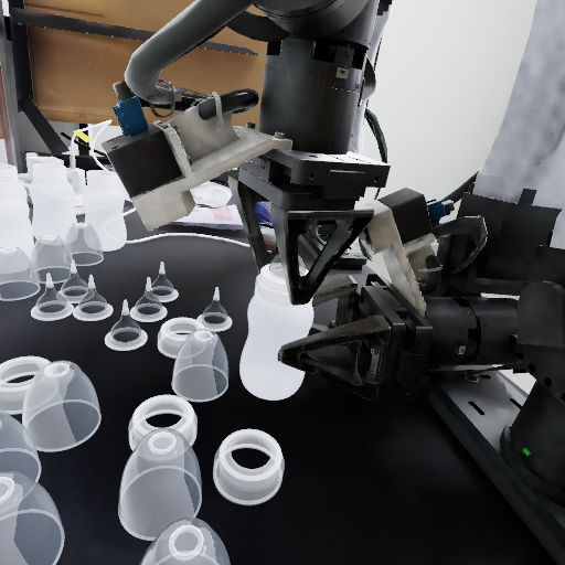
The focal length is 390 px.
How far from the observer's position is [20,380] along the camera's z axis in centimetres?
28.9

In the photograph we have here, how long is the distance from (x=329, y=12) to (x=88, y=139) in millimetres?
652

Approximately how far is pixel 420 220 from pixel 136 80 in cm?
19.6

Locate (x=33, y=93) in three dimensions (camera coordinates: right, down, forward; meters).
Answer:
(-0.455, -0.346, 0.710)

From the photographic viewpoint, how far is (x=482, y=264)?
0.964 ft

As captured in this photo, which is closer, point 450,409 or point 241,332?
point 450,409

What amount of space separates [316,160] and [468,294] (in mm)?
244

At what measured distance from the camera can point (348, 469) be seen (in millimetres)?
258

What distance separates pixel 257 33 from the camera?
18.1 centimetres

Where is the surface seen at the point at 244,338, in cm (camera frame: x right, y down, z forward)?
(-3.7, 5.5, 38.3)

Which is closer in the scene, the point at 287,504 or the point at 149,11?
the point at 287,504

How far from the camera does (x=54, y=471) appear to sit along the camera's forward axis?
0.227 meters

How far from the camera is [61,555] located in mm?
189

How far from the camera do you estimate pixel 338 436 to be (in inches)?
11.16

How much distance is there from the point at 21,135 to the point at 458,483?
977mm

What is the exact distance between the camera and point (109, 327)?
0.367 metres

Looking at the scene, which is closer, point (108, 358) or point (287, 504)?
point (287, 504)
